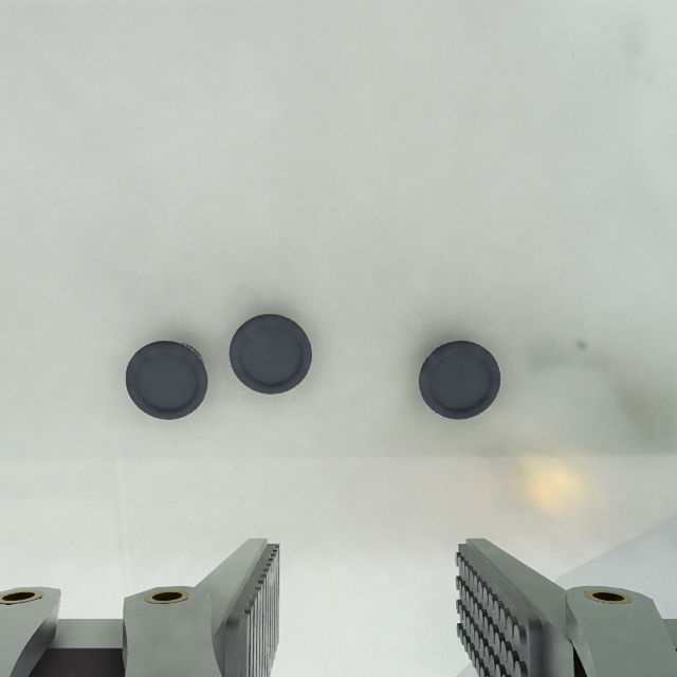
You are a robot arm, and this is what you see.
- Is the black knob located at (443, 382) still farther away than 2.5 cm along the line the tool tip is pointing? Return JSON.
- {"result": true}
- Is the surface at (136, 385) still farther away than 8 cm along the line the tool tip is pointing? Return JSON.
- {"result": false}
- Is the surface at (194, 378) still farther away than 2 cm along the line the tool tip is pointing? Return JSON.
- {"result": true}
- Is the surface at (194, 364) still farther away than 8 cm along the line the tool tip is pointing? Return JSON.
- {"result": false}
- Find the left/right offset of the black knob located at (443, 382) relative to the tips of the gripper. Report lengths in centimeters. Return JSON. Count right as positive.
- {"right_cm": 2.5}
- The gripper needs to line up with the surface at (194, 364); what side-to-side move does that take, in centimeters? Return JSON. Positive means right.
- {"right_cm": -5.0}
